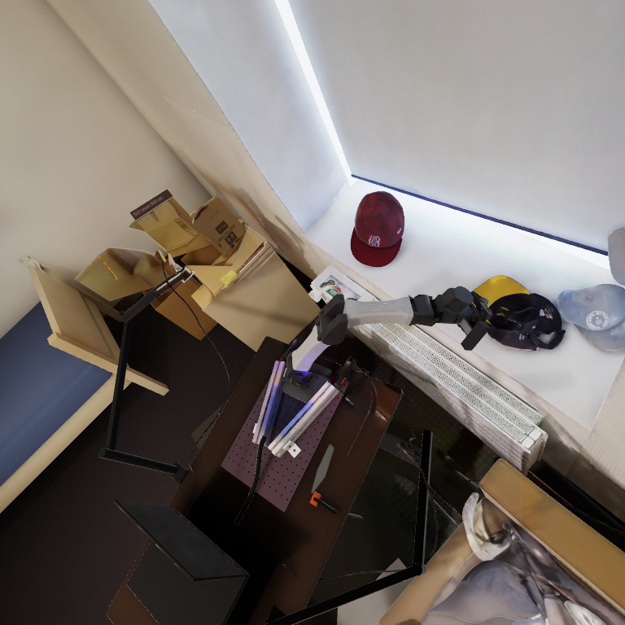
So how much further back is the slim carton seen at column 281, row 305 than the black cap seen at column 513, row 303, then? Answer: Approximately 1.02 m
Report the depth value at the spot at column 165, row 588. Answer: Approximately 1.20 m
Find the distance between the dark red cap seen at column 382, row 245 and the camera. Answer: Approximately 1.49 m
